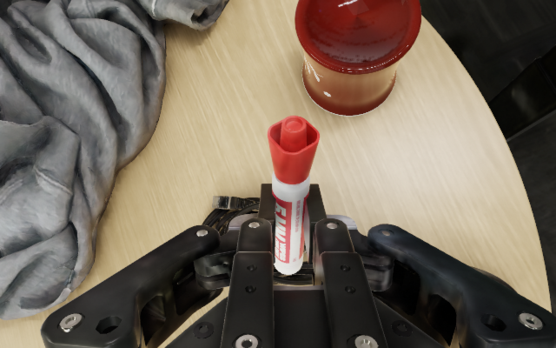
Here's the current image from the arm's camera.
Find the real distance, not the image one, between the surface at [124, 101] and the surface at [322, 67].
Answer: approx. 7.3 inches
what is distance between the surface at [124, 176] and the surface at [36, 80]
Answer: approx. 4.4 inches
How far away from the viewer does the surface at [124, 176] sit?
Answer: approx. 14.3 inches
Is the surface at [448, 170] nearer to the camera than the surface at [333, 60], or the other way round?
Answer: the surface at [333, 60]
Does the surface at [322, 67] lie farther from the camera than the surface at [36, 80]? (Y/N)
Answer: N
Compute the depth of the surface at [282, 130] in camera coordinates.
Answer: approx. 5.1 inches
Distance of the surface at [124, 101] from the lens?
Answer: approx. 12.9 inches
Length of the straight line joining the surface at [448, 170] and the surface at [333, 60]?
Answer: approx. 6.1 inches
